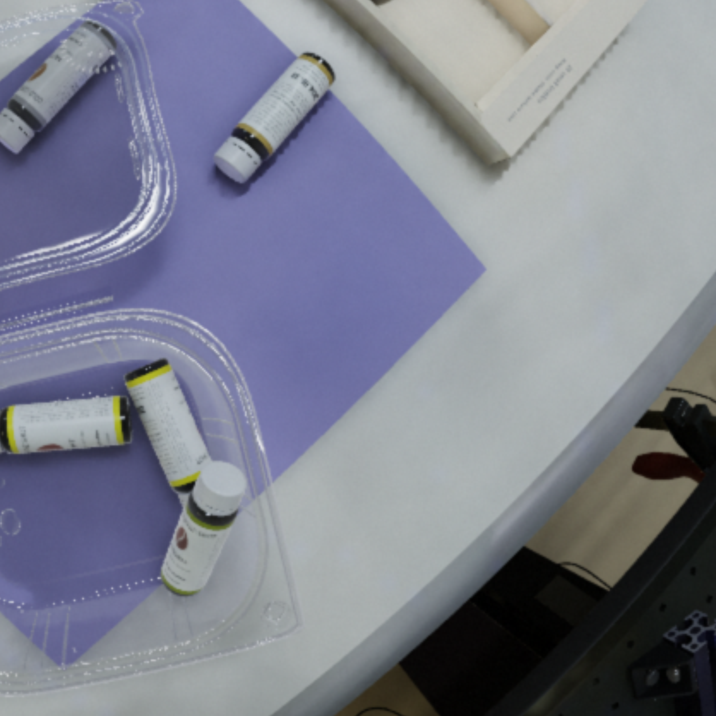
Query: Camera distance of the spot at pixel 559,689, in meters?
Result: 0.351 m
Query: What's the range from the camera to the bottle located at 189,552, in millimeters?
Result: 291 mm
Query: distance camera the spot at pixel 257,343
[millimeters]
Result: 341 mm
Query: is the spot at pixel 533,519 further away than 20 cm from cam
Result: Yes
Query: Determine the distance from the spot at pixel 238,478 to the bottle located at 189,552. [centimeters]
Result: 4.5 cm
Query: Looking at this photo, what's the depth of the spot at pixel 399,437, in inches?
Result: 14.4 in
